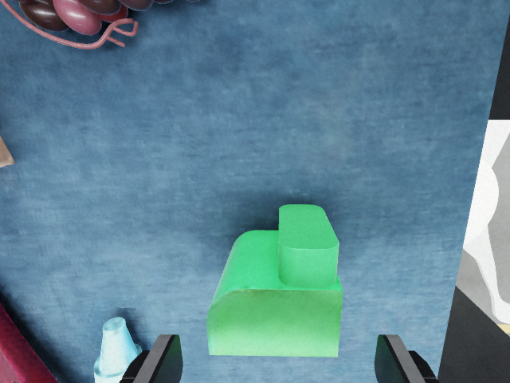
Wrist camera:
1. I need the width of the green block.
Options: 3.3 centimetres | 5.7 centimetres | 10.1 centimetres | 17.9 centimetres
5.7 centimetres
2. Give me the direct distance from the green block at (304, 289) to the dark red grapes at (84, 17).
Options: 16.4 centimetres | 7.7 centimetres | 3.6 centimetres | 1.7 centimetres
16.4 centimetres
3. What is the distance between the camera and the dark red grapes?
Options: 6.1 centimetres | 12.1 centimetres
12.1 centimetres
